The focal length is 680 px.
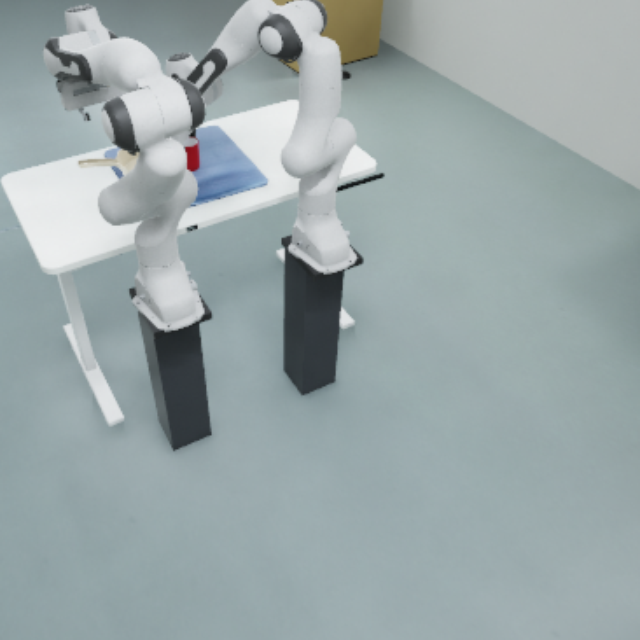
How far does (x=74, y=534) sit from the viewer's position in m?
2.067

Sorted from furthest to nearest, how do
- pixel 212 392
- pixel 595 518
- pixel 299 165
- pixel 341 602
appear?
1. pixel 212 392
2. pixel 595 518
3. pixel 341 602
4. pixel 299 165

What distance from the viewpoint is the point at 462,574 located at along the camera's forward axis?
2048mm

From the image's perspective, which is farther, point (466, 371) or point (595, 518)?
point (466, 371)

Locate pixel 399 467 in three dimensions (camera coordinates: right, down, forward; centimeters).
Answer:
(26.0, 48.6, 229.8)

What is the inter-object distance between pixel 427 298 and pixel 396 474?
89.0 centimetres

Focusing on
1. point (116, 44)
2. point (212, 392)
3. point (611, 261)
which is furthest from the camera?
point (611, 261)

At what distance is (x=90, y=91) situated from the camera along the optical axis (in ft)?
5.800

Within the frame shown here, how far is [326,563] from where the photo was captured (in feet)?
6.715

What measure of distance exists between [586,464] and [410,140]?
2145mm

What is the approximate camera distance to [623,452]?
7.835 feet

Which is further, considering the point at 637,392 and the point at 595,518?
the point at 637,392

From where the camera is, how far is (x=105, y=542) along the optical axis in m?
2.053

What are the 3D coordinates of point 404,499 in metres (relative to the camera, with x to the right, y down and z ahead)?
(0.266, 0.567, 2.215)

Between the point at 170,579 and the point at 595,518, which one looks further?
the point at 595,518

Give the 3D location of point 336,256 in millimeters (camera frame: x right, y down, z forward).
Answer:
(48, -189, 2017)

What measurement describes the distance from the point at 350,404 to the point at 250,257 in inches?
36.21

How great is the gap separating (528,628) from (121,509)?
1233mm

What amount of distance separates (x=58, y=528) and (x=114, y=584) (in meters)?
0.268

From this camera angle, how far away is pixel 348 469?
7.491 feet

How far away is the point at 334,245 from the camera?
2.006m

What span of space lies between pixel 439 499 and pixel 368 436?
0.317 metres

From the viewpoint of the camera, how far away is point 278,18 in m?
1.618
